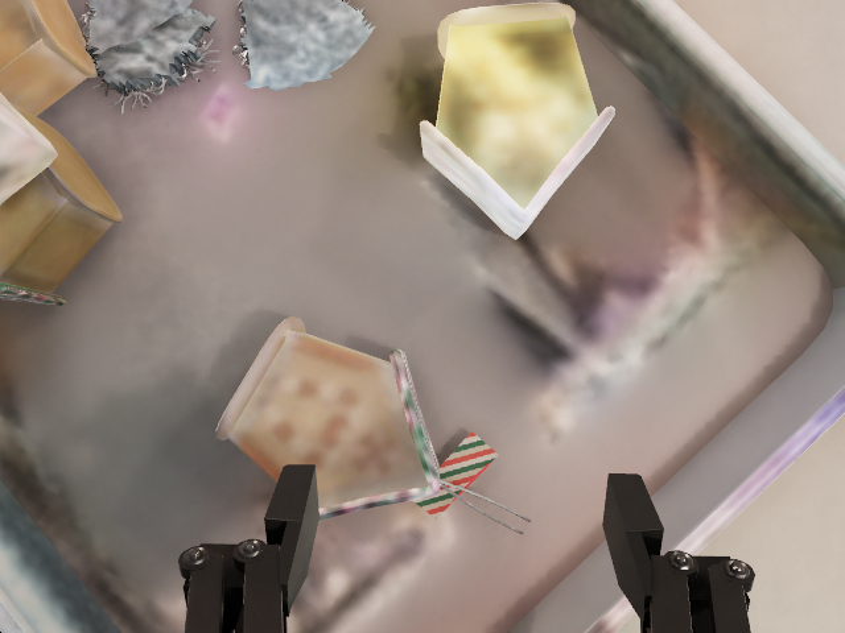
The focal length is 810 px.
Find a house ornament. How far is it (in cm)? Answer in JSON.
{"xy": [304, 388], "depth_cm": 28.7}
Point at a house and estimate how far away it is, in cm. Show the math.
Location: (538, 120)
Edge pixels: (444, 175), (574, 12)
Apparent size = sqrt((574 - 444)^2 + (175 - 12)^2) = 208 px
True size ≈ 7.7 cm
Depth = focal length * true size / apparent size = 810 * 7.7 / 208 = 30.0 cm
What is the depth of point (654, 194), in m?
0.333
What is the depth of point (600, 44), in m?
0.338
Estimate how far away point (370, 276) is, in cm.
33.3
